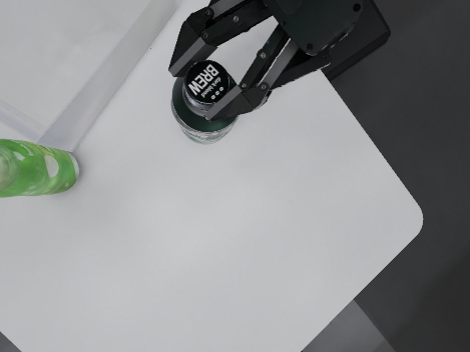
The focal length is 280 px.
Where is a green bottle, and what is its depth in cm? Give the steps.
Pixel: (38, 172)
Endpoints: (24, 141), (24, 196)
Size in the image = 196 − 141 = 55 px
Physical size ≈ 5.8 cm
Distance = focal length × physical size / size in the image = 280 × 5.8 / 55 = 29.5 cm
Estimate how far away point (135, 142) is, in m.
0.410
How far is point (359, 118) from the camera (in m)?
1.362
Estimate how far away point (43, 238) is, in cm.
38.6
